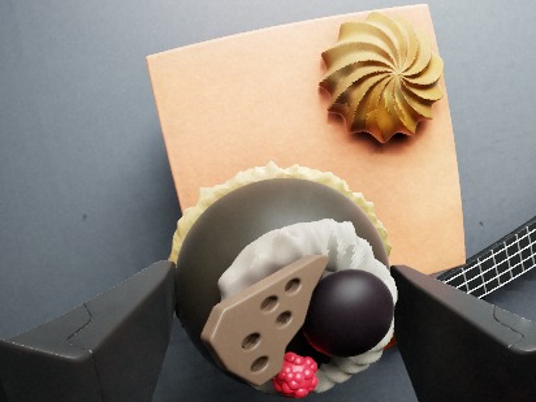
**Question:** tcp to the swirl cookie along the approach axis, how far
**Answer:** 2.7 centimeters

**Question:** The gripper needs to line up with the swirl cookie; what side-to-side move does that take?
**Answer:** 4.0 centimeters to the right

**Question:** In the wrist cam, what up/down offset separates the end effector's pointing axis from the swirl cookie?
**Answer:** 5.6 centimeters up

